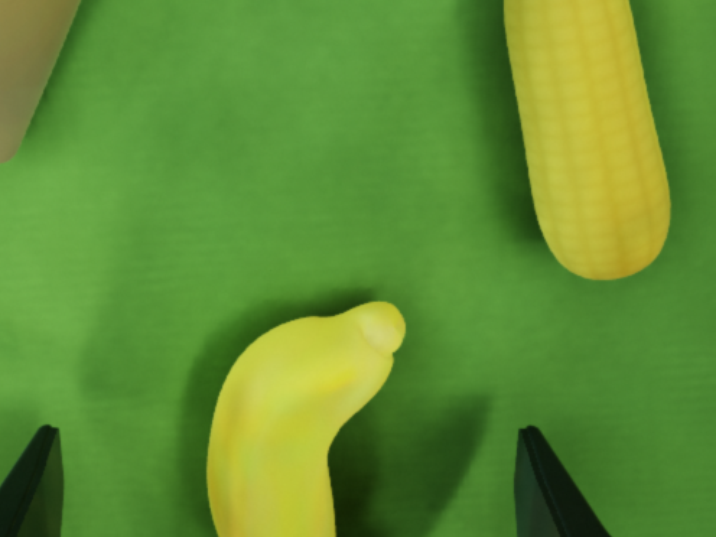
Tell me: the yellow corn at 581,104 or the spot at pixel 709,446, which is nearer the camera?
yellow corn at 581,104
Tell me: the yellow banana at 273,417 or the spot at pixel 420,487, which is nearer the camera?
yellow banana at 273,417
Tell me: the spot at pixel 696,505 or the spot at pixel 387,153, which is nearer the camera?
spot at pixel 387,153
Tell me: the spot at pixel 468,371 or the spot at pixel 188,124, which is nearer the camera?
spot at pixel 188,124
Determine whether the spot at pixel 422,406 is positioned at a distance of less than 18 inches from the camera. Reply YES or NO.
YES
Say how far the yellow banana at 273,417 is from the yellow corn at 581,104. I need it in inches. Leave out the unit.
2.5
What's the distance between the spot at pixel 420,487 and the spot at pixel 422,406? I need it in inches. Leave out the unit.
0.7
